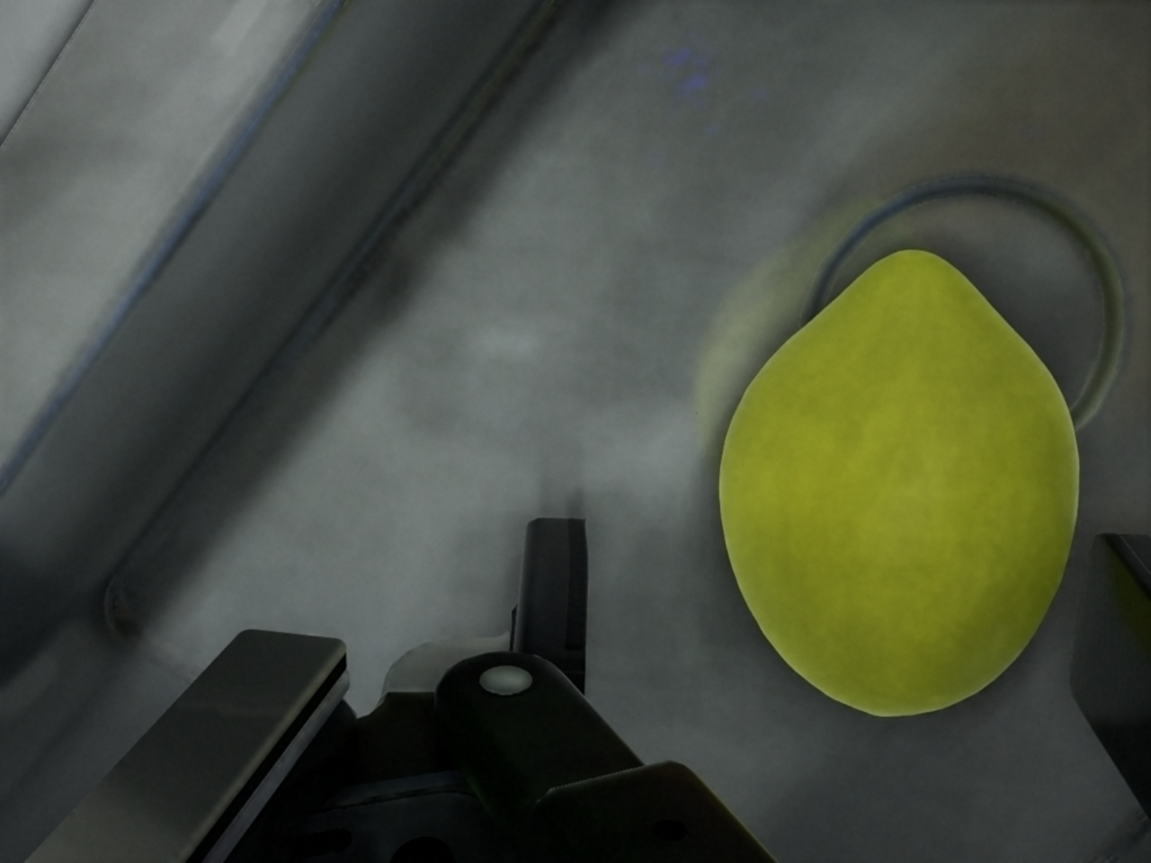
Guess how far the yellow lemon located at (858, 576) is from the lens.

14.8 centimetres

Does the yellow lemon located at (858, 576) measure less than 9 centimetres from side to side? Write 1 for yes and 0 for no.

1

